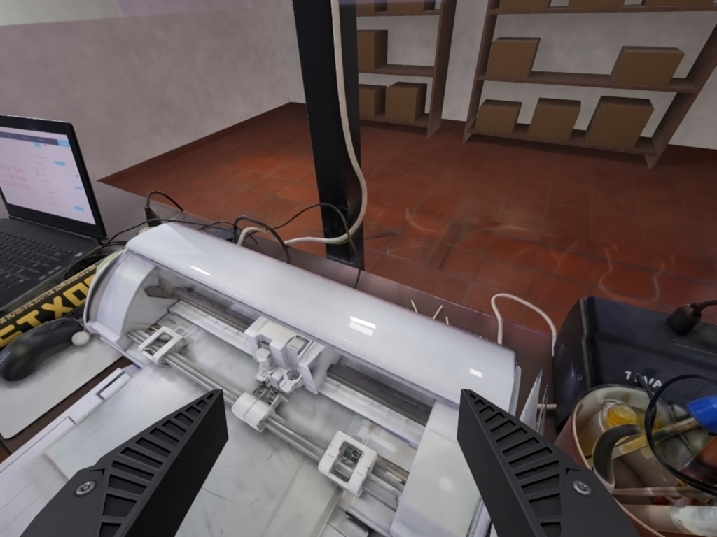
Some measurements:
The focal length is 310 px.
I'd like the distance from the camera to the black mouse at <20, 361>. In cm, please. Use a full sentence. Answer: In camera coordinates, the black mouse at <20, 361> has a depth of 45.6 cm.
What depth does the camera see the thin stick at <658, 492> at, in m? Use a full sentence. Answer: The camera is separated from the thin stick at <658, 492> by 0.285 m.
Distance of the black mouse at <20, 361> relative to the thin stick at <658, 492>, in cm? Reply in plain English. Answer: Straight-line distance, the thin stick at <658, 492> to the black mouse at <20, 361>: 79.5 cm.
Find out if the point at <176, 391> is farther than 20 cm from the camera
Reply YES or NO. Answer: YES
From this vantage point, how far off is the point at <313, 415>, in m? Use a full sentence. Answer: The camera sees the point at <313, 415> at a depth of 0.375 m.
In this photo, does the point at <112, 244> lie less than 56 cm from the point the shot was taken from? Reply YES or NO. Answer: NO
